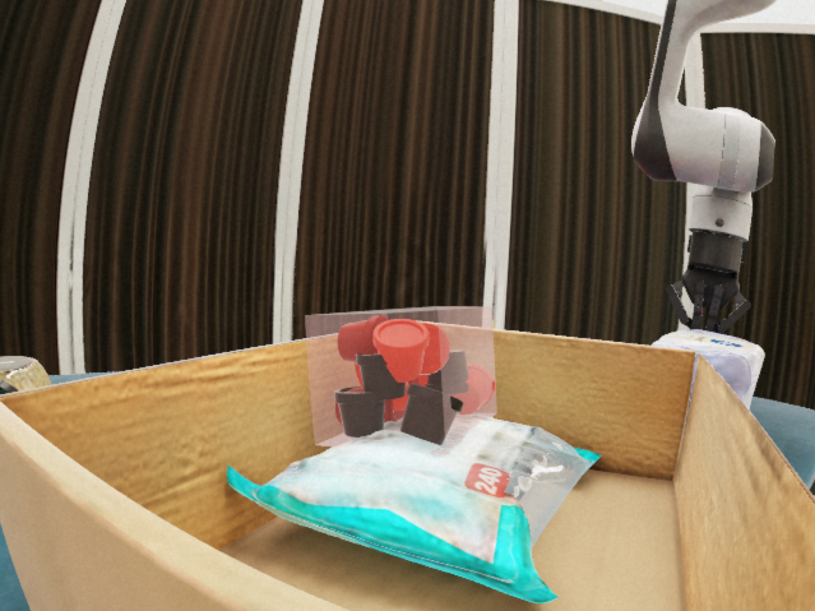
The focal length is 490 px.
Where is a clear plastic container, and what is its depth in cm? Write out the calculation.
Pixel: (413, 355)
Edges: (398, 308), (406, 448)
Span in the image = √((406 − 398)² + (448 − 308)²) = 140 px
Actual span ≈ 7.6 cm
Depth = focal length × actual span / span in the image = 490 × 7.6 / 140 = 26.6 cm
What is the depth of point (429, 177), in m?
1.179
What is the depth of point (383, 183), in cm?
114.5
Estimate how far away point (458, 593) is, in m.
0.219
